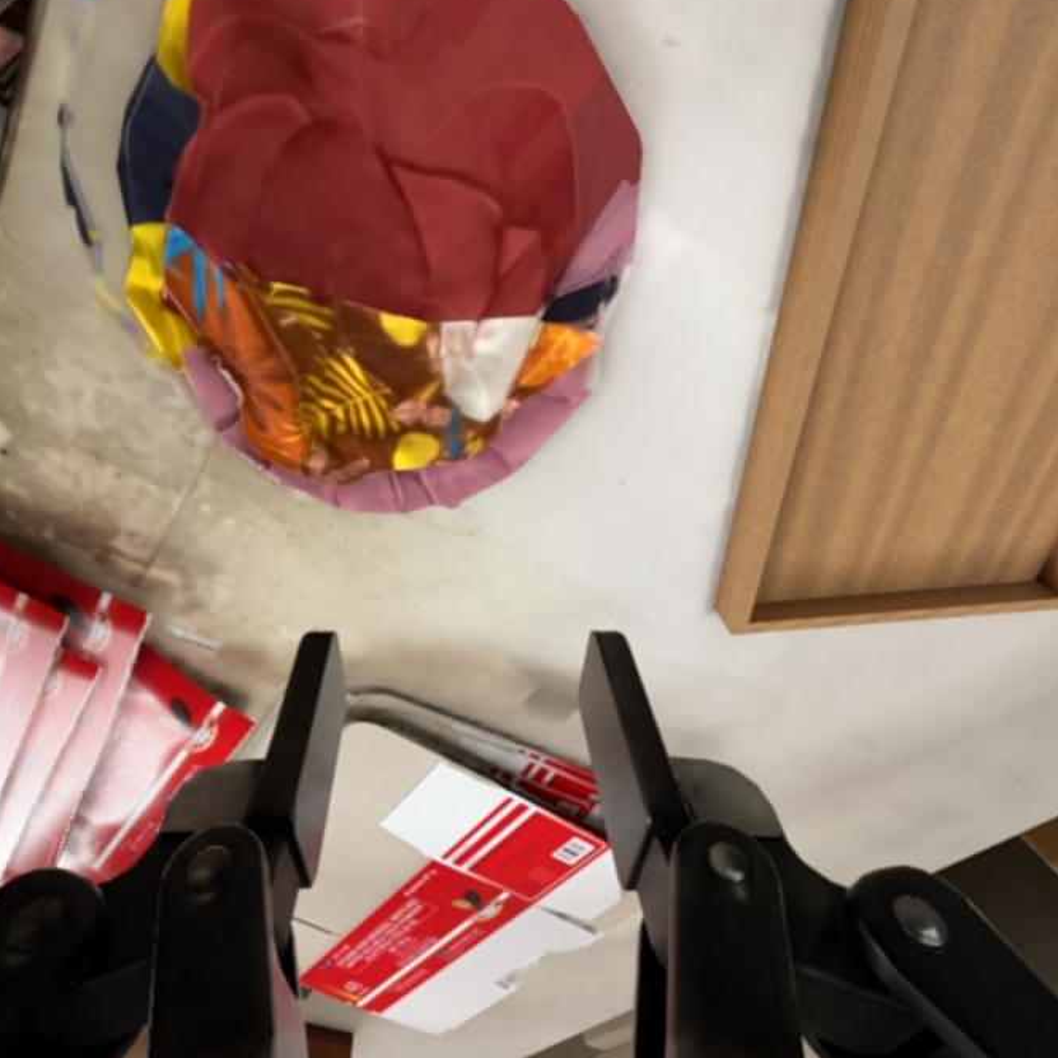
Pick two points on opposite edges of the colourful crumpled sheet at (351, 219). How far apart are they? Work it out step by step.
True span ~ 20.2 cm
Opposite edges: (126, 219), (637, 219)
Span in the image = 637 - 126 = 511 px
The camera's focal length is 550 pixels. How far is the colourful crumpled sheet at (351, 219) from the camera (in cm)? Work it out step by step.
Distance = focal length * true span / span in the image = 550 * 20.2 / 511 = 21.7 cm
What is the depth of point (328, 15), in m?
0.183
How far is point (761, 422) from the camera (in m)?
0.269
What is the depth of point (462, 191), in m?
0.208
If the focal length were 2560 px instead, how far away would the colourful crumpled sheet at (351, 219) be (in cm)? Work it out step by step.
Distance = focal length * true span / span in the image = 2560 * 20.2 / 511 = 101.2 cm
